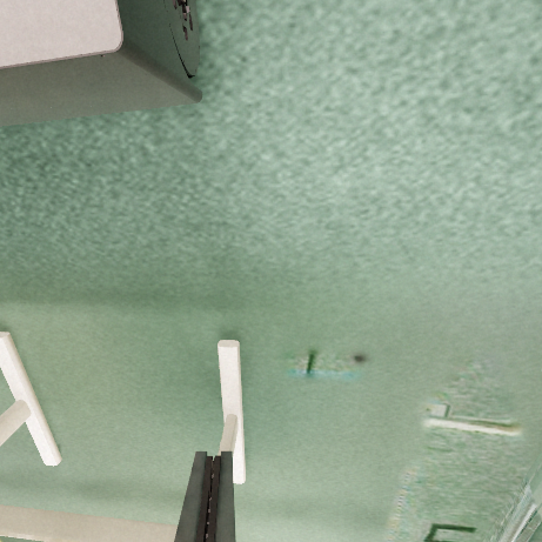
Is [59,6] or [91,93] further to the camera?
[91,93]

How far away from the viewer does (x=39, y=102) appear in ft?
1.326

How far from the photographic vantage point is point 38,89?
34.8 centimetres

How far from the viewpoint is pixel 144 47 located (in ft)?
1.000

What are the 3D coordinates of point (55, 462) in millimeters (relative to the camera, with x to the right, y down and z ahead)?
(-686, 612, 838)

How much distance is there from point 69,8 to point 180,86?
0.165 meters

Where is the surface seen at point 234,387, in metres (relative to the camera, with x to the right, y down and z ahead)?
(-0.096, 0.292, 0.713)

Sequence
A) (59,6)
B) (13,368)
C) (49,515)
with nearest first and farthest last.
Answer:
1. (59,6)
2. (49,515)
3. (13,368)

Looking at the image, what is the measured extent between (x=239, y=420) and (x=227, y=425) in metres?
0.050

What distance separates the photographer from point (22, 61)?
0.272 m

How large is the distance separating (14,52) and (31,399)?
872 millimetres

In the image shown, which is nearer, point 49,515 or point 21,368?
point 49,515

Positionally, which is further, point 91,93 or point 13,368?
point 13,368

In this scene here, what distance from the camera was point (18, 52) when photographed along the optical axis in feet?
0.885

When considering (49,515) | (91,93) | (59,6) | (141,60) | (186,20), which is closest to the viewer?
(59,6)

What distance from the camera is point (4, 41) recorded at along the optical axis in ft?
0.879

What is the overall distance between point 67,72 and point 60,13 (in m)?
0.051

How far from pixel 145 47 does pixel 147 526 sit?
2.325 ft

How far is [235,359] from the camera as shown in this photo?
27.16 inches

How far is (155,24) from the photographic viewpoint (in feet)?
1.109

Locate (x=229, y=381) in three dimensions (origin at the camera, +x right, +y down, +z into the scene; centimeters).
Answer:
(-10.6, 27.5, 70.8)

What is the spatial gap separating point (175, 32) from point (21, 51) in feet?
0.650

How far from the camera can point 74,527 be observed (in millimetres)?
478
